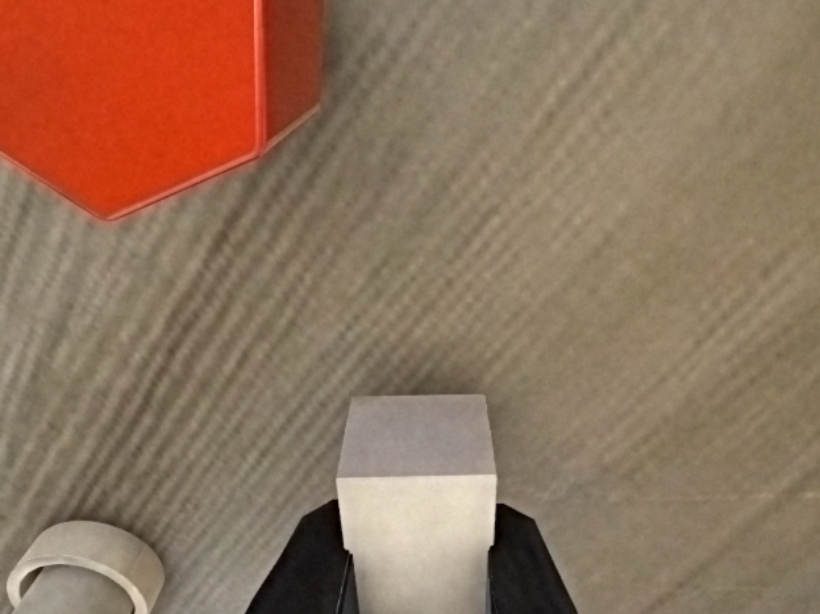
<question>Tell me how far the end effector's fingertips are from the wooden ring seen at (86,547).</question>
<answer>119 millimeters</answer>
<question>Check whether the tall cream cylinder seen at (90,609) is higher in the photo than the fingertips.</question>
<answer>no</answer>
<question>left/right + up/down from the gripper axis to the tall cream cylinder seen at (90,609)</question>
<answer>left 101 millimeters, then down 49 millimeters</answer>
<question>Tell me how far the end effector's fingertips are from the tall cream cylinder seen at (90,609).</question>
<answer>114 millimeters</answer>
